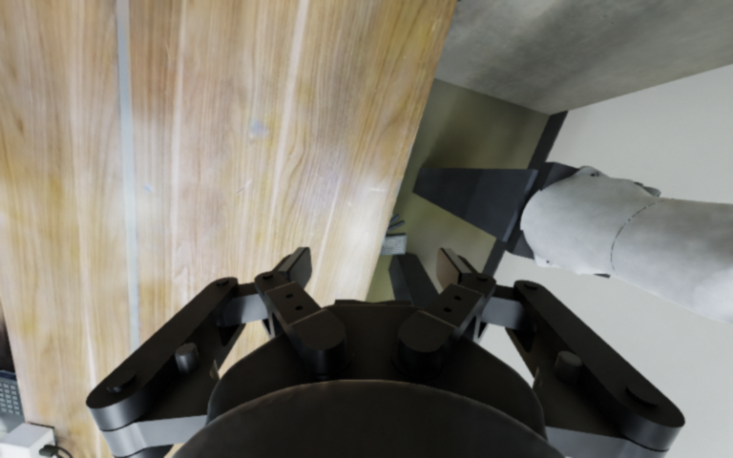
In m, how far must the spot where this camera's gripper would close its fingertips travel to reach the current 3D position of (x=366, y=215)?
0.27

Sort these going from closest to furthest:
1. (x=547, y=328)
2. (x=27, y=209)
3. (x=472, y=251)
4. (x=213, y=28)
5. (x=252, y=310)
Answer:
(x=547, y=328), (x=252, y=310), (x=213, y=28), (x=27, y=209), (x=472, y=251)

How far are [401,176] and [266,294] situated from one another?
1.149 feet

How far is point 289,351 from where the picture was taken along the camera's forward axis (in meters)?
0.07

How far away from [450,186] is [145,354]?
78.5cm

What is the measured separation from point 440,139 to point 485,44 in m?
0.45

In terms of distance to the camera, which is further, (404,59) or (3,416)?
(3,416)

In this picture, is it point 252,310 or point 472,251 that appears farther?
point 472,251

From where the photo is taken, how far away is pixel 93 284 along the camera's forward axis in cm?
45.4

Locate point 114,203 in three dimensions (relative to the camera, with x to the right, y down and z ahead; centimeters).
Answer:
(-46.6, -4.7, 41.0)

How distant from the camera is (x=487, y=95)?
3.738 ft

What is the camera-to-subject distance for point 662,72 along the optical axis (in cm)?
68.3

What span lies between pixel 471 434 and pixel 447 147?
134.0 centimetres

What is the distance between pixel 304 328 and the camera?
0.06 metres

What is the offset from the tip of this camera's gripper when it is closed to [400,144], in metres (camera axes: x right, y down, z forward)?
(0.054, -0.166, 0.228)

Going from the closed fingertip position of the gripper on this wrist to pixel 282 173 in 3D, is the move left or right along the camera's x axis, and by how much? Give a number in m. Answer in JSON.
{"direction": "left", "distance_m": 0.154}

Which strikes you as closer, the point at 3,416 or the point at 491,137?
the point at 3,416

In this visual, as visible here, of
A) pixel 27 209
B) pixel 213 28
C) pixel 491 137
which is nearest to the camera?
pixel 213 28

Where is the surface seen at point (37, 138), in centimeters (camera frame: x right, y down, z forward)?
(-56.2, -15.4, 37.9)

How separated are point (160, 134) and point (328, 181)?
0.962ft

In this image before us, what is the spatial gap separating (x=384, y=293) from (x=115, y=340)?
3.869 feet

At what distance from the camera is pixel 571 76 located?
82.2 cm

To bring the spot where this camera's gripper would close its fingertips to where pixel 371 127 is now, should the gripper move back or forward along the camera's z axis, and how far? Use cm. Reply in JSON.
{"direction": "forward", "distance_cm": 22.0}

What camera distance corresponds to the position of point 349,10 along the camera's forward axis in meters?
0.33

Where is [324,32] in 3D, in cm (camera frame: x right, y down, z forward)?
(-6.4, -30.1, 34.0)

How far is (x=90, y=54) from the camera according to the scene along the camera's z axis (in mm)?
347

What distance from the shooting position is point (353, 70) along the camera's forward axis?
354 millimetres
